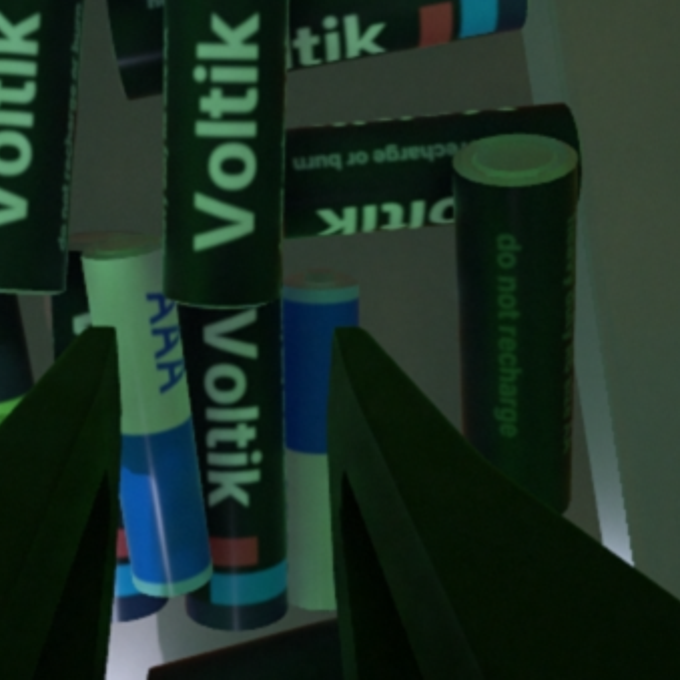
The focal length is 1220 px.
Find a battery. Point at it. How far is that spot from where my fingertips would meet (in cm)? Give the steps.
Where the fingertips would meet: at (224, 374), depth ~ 12.6 cm
Battery: at (229, 3), depth ~ 13.0 cm
Forward = object depth - fingertip depth = 13.0 - 12.6 = 0.4 cm
Right of the fingertips ~ 0.1 cm
Down from the fingertips ~ -3.9 cm
Straight-line distance = sqrt(forward**2 + right**2 + down**2) = sqrt(0.4**2 + 0.1**2 + (-3.9)**2) = 3.9 cm
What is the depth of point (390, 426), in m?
0.10
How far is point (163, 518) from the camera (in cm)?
14.9
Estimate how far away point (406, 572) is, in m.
0.08
